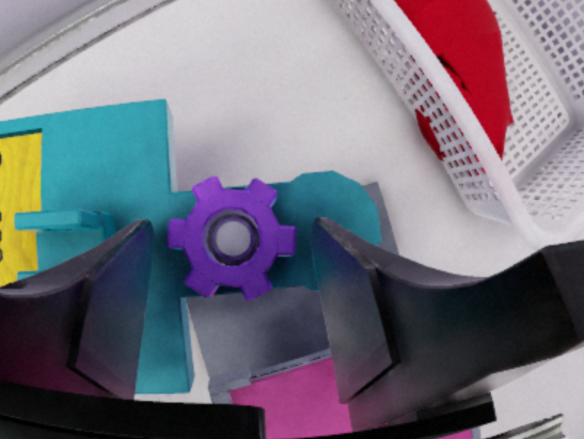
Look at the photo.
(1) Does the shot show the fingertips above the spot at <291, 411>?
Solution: Yes.
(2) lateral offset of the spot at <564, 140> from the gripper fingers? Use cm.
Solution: 34.7 cm right, approximately.
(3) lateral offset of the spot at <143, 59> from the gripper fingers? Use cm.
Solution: 7.7 cm left, approximately.
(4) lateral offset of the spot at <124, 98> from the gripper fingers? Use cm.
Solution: 9.2 cm left, approximately.
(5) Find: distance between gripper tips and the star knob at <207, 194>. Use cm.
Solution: The gap is 1.3 cm.
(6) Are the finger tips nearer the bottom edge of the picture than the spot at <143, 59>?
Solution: Yes.
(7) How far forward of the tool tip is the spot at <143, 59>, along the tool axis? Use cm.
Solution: 21.3 cm in the pointing direction.
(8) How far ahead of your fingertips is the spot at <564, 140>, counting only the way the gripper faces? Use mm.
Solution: Looks like 142 mm.
